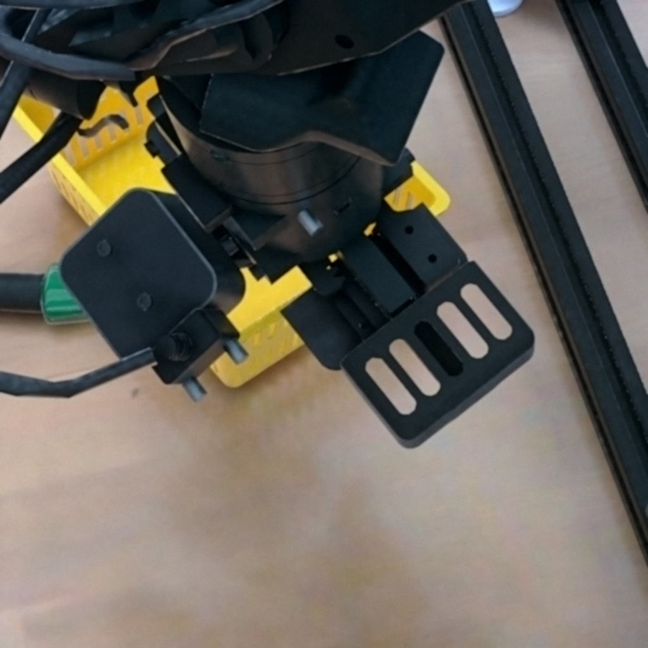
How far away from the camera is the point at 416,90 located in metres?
0.49

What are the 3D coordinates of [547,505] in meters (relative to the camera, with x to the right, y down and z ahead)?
(0.086, 0.070, 0.734)

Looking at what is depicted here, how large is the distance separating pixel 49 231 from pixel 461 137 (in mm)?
182

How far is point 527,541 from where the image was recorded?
2.383 feet

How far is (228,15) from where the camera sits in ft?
1.41

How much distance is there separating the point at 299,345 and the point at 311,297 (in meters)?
0.14

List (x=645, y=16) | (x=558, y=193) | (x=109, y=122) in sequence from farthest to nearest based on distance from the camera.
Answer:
(x=645, y=16) > (x=558, y=193) > (x=109, y=122)

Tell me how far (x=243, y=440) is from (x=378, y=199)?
0.599 ft

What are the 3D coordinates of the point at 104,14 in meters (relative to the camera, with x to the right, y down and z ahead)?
(-0.053, -0.074, 0.458)

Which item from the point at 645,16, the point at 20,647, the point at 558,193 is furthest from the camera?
the point at 645,16

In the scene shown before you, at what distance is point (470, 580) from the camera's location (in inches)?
28.26

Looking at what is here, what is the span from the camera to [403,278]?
0.61 metres

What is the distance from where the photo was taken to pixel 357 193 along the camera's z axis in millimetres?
564

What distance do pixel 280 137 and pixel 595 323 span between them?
30.0 cm

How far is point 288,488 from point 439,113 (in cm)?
19.3

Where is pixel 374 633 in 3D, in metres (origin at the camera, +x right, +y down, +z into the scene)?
(0.019, 0.115, 0.707)

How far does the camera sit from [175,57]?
1.474 ft

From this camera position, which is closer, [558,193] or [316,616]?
[316,616]

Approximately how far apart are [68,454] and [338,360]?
17.0 centimetres

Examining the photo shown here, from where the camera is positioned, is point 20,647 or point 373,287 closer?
point 373,287

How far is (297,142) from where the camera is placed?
493mm

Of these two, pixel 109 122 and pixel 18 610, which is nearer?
pixel 109 122

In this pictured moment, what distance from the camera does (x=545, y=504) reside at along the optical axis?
0.73 meters
